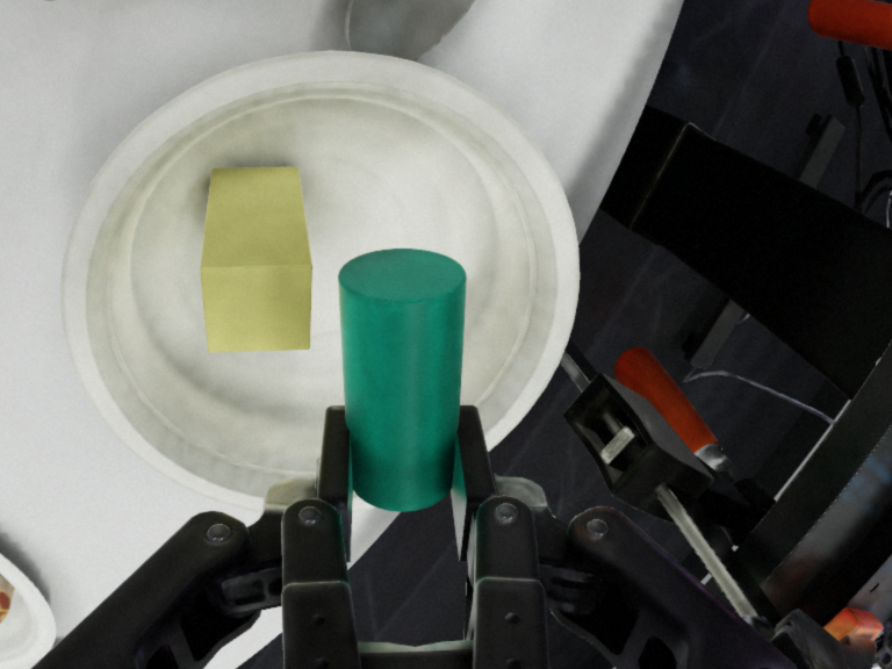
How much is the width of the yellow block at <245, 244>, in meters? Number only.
0.029
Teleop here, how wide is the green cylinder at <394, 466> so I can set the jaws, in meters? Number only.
0.027
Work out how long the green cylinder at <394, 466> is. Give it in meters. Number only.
0.065
